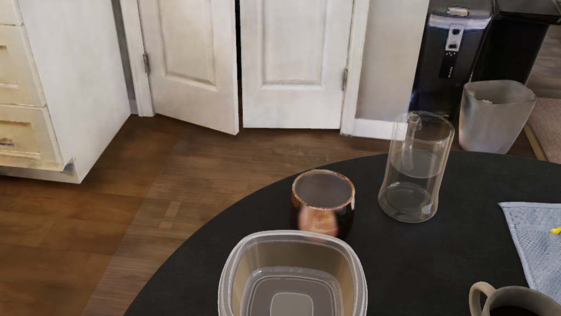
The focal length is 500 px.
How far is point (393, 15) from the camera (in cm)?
199.3
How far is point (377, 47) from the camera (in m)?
2.077
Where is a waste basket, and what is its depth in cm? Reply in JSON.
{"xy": [481, 108], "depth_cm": 204.3}
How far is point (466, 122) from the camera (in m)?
2.155
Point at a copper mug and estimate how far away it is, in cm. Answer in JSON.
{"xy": [318, 197], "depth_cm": 75.9}
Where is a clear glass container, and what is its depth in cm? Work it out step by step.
Location: (423, 135)
Endpoints: (402, 221), (427, 112)
Size in pixels = sqrt((427 - 402)^2 + (221 - 112)^2) = 112 px
Real size: about 17.2 cm
Depth = focal length * real size / size in pixels = 500 * 17.2 / 112 = 76.8 cm
